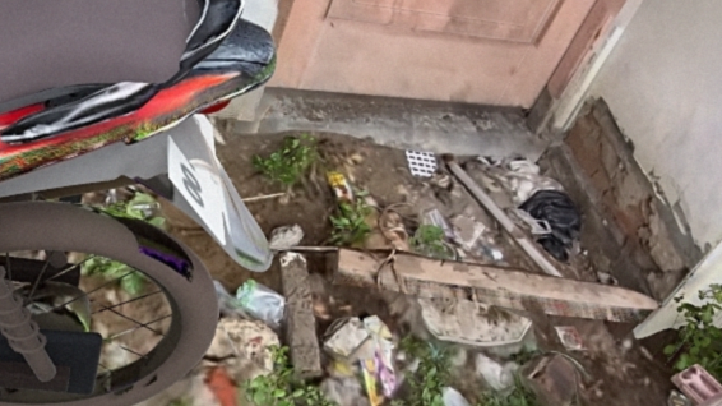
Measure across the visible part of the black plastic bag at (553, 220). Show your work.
Real size ≈ 19.6 cm
Edges: (538, 190), (570, 251)
Apparent size = √((570 - 538)² + (251 - 190)²) = 69 px
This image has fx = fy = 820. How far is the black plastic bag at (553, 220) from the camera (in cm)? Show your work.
Distance from the camera = focal length × real size / apparent size = 820 × 19.6 / 69 = 232.9 cm
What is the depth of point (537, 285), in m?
1.947
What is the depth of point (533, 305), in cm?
194.6
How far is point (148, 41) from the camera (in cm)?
85.0
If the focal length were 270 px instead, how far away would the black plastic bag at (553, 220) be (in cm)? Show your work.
Distance from the camera = focal length × real size / apparent size = 270 × 19.6 / 69 = 76.7 cm
